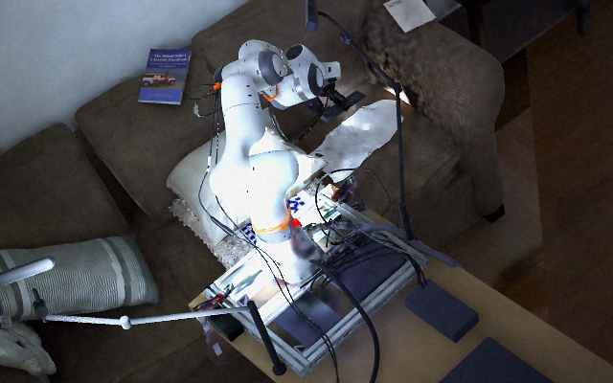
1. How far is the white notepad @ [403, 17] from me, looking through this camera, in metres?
The white notepad @ [403, 17] has a depth from the camera of 4.1 m.
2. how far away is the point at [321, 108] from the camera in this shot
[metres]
Measured from the camera, the point at [321, 108] is 3.7 m away.
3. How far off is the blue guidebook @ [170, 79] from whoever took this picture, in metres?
Looking through the camera, the blue guidebook @ [170, 79] is about 4.0 m away.
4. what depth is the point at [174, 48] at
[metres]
Relative to the camera, the point at [174, 48] sits at a depth of 4.1 m.
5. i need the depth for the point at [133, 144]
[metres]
The point at [133, 144] has a depth from the camera of 3.9 m.
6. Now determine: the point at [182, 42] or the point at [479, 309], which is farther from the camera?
Given the point at [182, 42] and the point at [479, 309], the farther one from the lens is the point at [182, 42].
